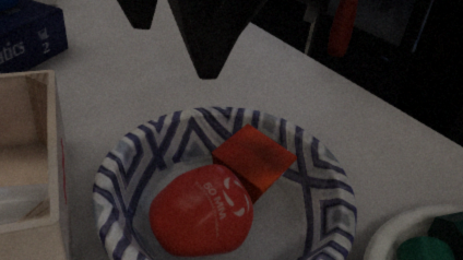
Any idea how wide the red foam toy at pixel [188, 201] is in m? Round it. Roughly 0.05 m.
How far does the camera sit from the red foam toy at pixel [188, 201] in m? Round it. Roughly 0.22 m.
